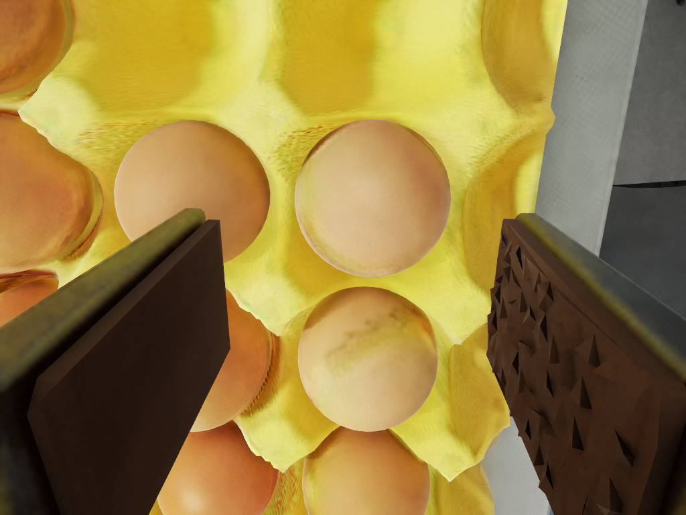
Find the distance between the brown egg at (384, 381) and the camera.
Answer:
137 mm.
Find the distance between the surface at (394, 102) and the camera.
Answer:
140 mm.
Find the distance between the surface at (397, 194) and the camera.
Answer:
120 mm.
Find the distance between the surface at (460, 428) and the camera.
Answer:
154 mm.
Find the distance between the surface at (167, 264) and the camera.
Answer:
64 mm.
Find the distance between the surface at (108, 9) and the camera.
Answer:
138 mm.
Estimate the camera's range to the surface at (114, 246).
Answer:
147 mm.
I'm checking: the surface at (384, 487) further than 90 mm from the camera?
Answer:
Yes.
